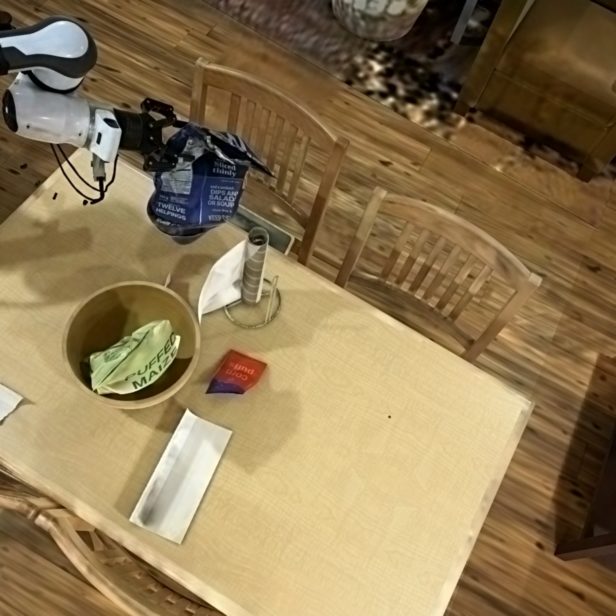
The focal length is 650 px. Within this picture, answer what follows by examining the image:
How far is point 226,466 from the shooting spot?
1381mm

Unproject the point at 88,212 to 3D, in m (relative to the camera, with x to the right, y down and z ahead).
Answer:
(-0.539, -0.233, 1.596)

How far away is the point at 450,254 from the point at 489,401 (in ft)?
1.298

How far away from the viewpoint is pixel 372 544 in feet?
4.437

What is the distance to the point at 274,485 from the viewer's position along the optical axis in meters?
1.377

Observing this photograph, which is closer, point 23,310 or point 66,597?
point 23,310

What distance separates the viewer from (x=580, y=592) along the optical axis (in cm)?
212.9

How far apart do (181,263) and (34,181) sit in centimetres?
126.3

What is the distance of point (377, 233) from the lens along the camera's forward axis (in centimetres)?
262.3

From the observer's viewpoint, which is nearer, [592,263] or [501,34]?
[501,34]

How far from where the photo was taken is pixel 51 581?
193.6 cm

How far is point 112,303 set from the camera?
4.668 feet

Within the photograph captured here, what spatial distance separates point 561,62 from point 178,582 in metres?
2.314

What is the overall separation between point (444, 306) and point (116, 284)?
0.915 metres

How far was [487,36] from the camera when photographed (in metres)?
2.558

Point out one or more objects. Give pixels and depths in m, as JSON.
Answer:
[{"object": "chair", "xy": [141, 606], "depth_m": 1.149}, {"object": "dark blue chips bag", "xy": [219, 183], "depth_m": 1.448}, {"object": "green bag", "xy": [136, 350], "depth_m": 1.116}, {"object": "white paper", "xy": [173, 484], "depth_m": 1.350}]

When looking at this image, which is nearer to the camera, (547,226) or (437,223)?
(437,223)

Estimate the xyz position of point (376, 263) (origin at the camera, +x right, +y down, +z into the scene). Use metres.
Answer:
(0.268, -0.173, 2.561)
